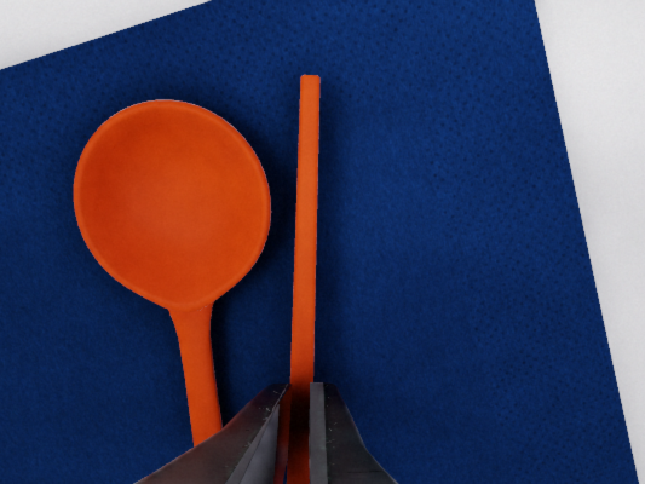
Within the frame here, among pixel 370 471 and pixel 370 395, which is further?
pixel 370 395

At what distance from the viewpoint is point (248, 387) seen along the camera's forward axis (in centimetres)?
15.7

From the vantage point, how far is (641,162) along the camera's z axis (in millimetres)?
144

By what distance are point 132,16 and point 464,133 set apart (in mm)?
78

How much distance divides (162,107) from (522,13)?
0.079m

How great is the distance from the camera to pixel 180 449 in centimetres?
16.1

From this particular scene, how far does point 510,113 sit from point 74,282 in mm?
109

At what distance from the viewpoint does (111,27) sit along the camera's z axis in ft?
0.461

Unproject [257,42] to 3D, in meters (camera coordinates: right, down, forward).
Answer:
(-0.014, -0.043, 0.137)

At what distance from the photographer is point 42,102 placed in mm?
142

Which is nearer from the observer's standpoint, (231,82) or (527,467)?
(231,82)

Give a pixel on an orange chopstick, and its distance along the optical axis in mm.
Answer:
[309, 217], 134 mm

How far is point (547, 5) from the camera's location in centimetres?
13.6

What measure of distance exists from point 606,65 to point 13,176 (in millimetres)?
137

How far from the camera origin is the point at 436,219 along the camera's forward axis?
145 mm

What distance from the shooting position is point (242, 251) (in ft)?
0.461

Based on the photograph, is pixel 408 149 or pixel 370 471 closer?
pixel 370 471

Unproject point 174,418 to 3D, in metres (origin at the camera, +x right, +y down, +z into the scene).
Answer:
(-0.037, 0.044, 0.159)

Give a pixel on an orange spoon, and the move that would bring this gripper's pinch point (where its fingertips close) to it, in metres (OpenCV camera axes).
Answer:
[165,183], offset (-0.031, -0.040, 0.004)
